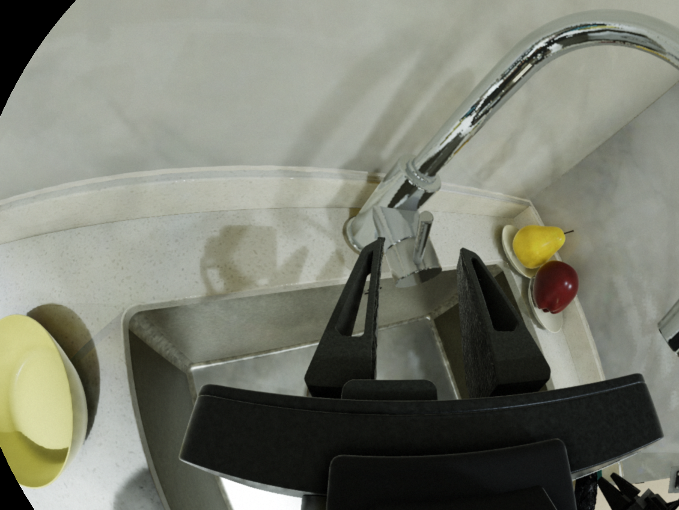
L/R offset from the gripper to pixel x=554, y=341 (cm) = right 28.1
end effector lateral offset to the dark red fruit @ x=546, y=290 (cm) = right 23.6
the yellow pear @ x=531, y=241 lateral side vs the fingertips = right
